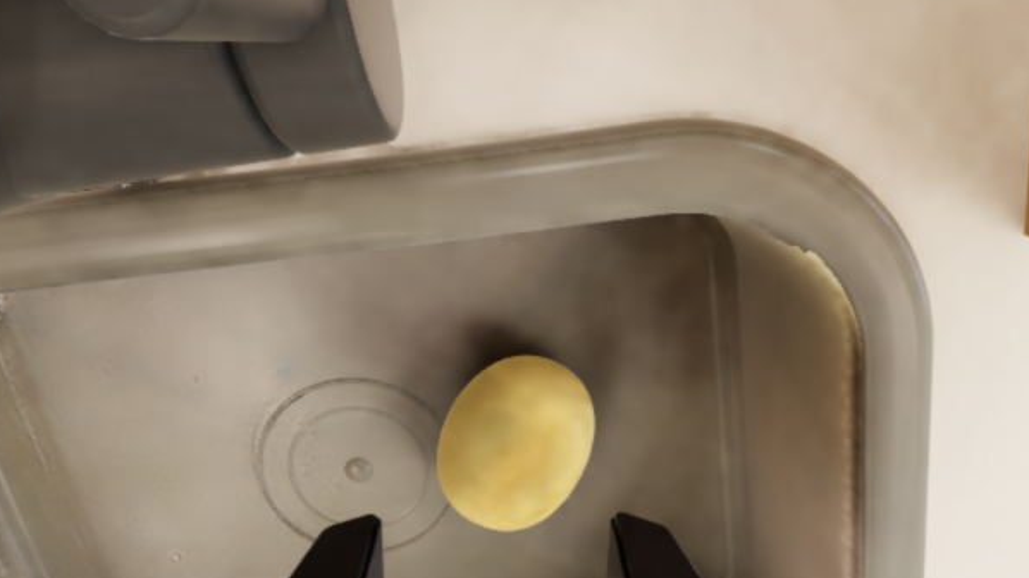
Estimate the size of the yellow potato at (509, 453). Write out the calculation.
Actual size ≈ 4.5 cm
Edge pixels: (475, 522), (555, 362)
Size in the image = sqrt((555 - 475)^2 + (522 - 362)^2) = 179 px
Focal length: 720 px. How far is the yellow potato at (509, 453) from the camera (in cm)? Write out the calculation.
Distance from the camera = focal length * actual size / size in the image = 720 * 4.5 / 179 = 18.1 cm
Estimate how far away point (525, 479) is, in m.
0.168
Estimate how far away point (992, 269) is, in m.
0.121
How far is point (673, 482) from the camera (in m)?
0.204
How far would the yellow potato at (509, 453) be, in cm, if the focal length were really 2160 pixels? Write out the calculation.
Distance from the camera = focal length * actual size / size in the image = 2160 * 4.5 / 179 = 54.3 cm
